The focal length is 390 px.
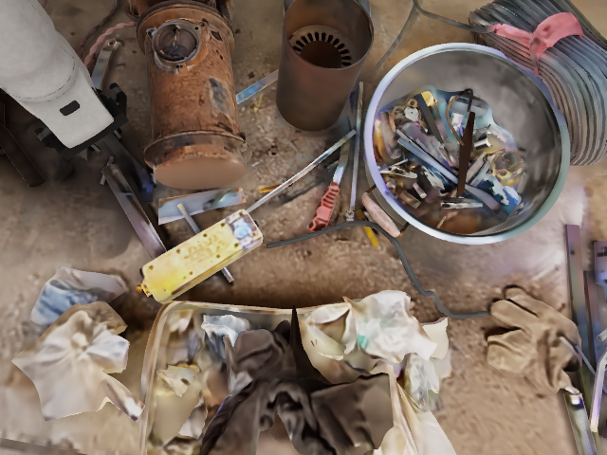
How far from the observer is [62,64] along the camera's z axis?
1.370ft

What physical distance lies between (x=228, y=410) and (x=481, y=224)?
0.48 m

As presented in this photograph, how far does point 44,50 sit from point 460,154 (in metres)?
0.58

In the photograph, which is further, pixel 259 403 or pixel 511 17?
pixel 511 17

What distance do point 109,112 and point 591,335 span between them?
86.0 centimetres

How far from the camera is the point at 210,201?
2.149 ft

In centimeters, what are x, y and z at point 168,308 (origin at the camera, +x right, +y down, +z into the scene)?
(-18.2, 10.9, 52.0)

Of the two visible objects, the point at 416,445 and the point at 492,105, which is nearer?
the point at 416,445

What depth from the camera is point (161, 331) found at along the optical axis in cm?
51.2

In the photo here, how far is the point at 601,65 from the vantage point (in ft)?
1.82

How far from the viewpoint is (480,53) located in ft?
2.02

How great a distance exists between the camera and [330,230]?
2.126 ft

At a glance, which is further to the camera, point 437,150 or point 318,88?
point 437,150

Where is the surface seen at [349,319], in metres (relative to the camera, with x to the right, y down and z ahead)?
(0.064, 0.128, 0.533)

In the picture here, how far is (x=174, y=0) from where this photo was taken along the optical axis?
0.56 m

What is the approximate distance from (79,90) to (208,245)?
0.859ft

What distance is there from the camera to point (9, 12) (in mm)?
333
